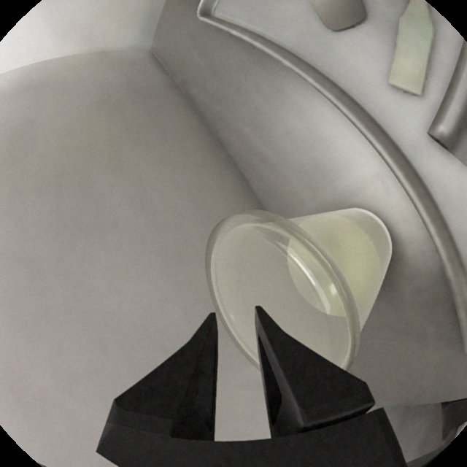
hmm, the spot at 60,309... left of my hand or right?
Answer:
Left
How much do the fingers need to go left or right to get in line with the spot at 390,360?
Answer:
Right 19.3 cm
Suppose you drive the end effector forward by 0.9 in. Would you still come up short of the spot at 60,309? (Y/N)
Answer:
Y
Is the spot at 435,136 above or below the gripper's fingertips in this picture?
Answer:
Above
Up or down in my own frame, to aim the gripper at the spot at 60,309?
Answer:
Down
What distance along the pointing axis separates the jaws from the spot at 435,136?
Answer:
1.8 cm
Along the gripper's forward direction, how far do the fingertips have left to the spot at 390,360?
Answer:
1.5 cm
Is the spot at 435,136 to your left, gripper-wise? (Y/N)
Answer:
N
